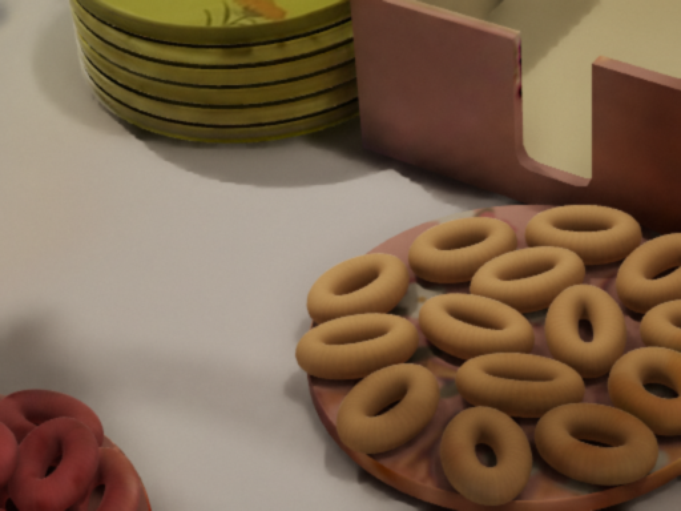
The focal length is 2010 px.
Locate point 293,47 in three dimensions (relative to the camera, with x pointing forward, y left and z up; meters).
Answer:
(0.521, 0.012, 0.054)

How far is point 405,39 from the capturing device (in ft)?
1.646

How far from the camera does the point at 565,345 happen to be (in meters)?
0.448

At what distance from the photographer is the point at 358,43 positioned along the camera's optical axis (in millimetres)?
512

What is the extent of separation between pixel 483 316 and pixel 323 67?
0.100 m

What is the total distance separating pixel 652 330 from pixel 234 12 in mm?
144

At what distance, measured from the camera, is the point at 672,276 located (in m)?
0.463

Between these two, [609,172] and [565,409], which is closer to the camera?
[565,409]

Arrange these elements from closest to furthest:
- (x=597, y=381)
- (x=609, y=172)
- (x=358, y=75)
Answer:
(x=597, y=381)
(x=609, y=172)
(x=358, y=75)

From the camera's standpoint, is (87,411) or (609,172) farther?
(609,172)

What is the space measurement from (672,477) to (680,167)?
0.081 m

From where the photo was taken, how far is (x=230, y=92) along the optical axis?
52.7cm

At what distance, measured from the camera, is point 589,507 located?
425 millimetres

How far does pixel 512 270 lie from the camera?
471 millimetres

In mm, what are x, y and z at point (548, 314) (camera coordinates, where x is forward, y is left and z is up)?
(458, -47, -14)

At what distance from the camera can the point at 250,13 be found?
0.519 meters

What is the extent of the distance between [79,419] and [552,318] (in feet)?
0.357
